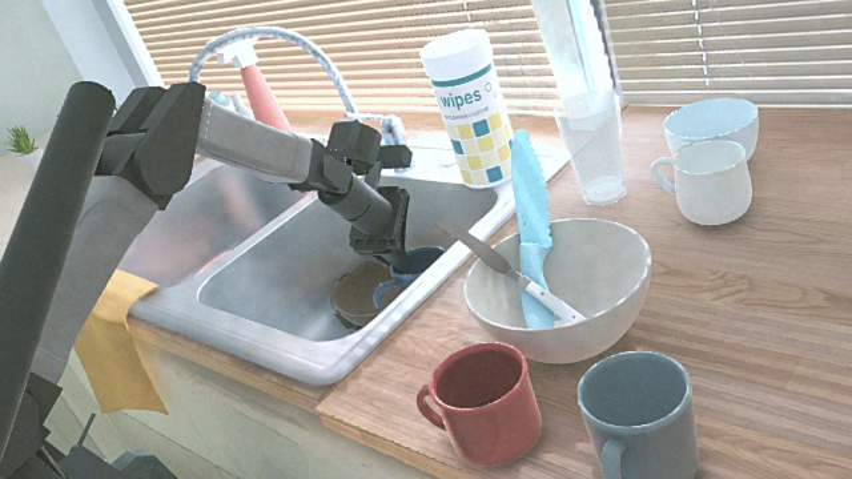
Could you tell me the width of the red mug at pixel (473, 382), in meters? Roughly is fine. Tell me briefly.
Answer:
Just about 0.11 metres.
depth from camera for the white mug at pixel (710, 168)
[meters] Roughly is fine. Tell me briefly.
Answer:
Close to 0.98 metres.
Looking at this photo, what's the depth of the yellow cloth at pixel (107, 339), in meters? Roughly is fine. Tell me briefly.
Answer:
Its depth is about 1.20 metres.
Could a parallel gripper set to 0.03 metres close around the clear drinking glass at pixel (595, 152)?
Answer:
No
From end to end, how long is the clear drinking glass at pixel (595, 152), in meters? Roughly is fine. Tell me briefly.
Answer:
Around 0.15 metres, longest side.
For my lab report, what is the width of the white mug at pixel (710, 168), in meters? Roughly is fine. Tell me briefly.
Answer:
Around 0.09 metres, I'd say.
